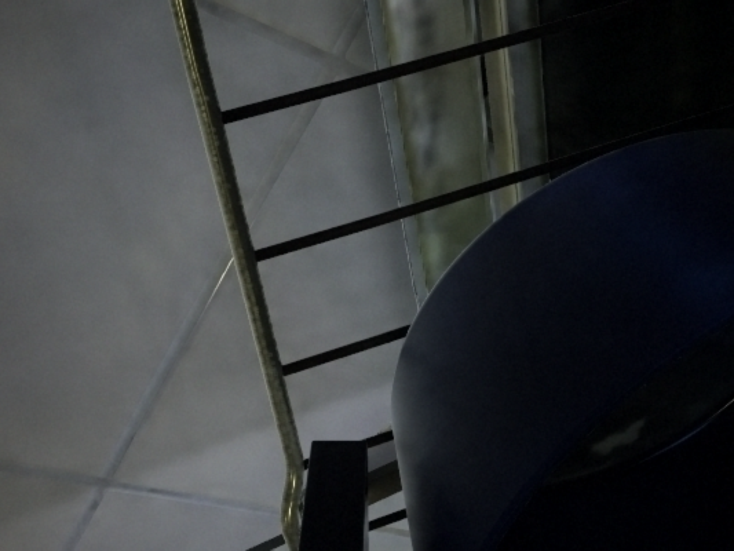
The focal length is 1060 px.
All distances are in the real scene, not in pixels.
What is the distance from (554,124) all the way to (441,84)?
0.021m

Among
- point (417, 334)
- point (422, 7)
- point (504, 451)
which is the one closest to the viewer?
point (504, 451)

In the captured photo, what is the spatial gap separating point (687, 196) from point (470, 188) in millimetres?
32

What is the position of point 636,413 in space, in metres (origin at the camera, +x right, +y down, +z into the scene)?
(0.045, 0.023, 0.175)

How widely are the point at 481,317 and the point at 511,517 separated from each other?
3.0 centimetres

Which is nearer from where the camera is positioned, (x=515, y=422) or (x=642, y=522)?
(x=515, y=422)

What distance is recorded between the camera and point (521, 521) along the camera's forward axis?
120mm

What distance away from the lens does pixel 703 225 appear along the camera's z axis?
0.378 ft

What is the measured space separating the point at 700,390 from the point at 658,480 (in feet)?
0.055

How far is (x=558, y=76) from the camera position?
18.0 centimetres

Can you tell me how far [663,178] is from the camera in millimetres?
129

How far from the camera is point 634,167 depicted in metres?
0.135

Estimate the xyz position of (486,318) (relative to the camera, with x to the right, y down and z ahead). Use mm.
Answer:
(14, 5, 127)

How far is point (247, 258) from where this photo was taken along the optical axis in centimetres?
13.6

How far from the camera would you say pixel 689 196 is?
4.82 inches

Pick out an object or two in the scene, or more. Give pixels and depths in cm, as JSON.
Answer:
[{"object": "oven rack", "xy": [233, 221], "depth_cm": 13.2}]

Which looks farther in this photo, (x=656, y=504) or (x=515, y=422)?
(x=656, y=504)

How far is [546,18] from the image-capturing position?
0.567 feet
